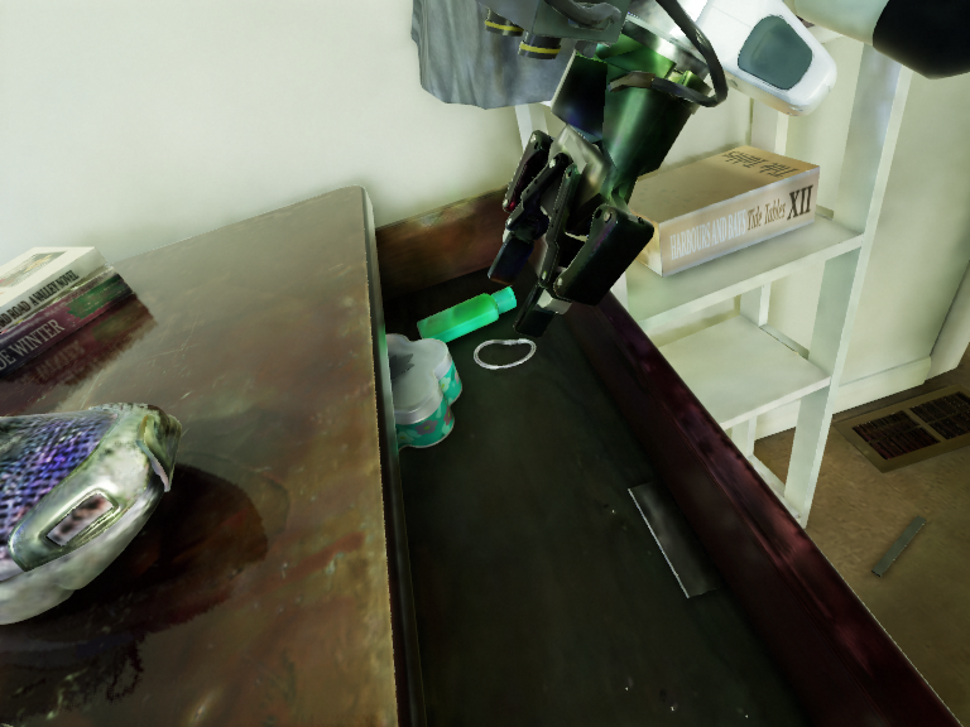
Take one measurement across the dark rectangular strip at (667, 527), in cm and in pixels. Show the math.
Real size: about 7.5 cm
Edge pixels: (641, 484), (706, 591)
Size in pixels = sqrt((706 - 641)^2 + (591 - 484)^2) = 125 px
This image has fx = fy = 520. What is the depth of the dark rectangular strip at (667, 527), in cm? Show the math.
Depth = focal length * real size / size in pixels = 520 * 7.5 / 125 = 31.2 cm
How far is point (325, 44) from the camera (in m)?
0.538
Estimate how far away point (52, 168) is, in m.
0.554
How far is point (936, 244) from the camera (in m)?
0.892
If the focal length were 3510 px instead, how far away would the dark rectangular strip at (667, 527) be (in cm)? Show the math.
Depth = focal length * real size / size in pixels = 3510 * 7.5 / 125 = 210.6 cm
